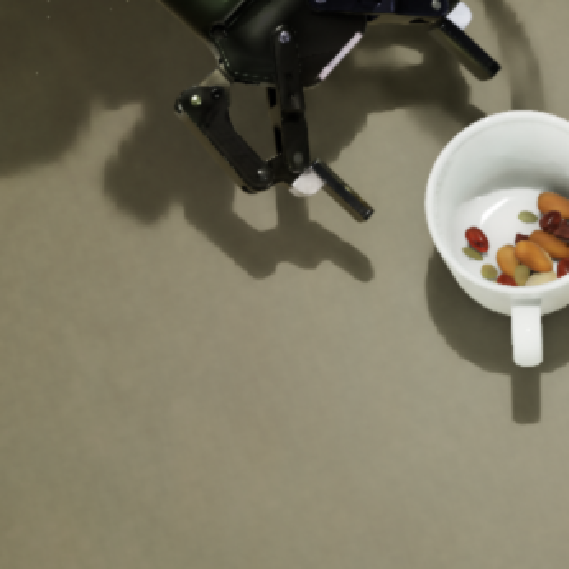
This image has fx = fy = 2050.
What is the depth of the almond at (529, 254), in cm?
102.5
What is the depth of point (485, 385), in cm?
100.0
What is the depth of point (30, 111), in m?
1.056
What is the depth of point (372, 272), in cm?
102.1
